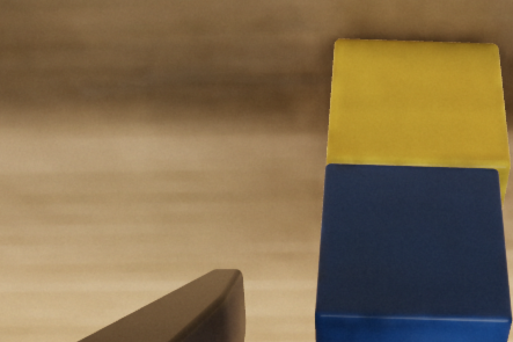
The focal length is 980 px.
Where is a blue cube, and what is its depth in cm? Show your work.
Pixel: (400, 264)
Edge pixels: (317, 283), (509, 288)
Apparent span = √((509 - 317)² + (288 - 283)²) = 192 px
Physical span ≈ 2.5 cm
Distance = focal length × physical span / apparent span = 980 × 2.5 / 192 = 12.8 cm
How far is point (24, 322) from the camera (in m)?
0.226
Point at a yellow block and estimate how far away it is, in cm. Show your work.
Pixel: (372, 122)
Edge pixels: (330, 112), (506, 125)
Apparent span = √((506 - 330)² + (125 - 112)²) = 176 px
Physical span ≈ 2.7 cm
Distance = focal length × physical span / apparent span = 980 × 2.7 / 176 = 15.0 cm
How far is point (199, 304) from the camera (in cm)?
11.9
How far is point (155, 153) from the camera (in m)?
0.184
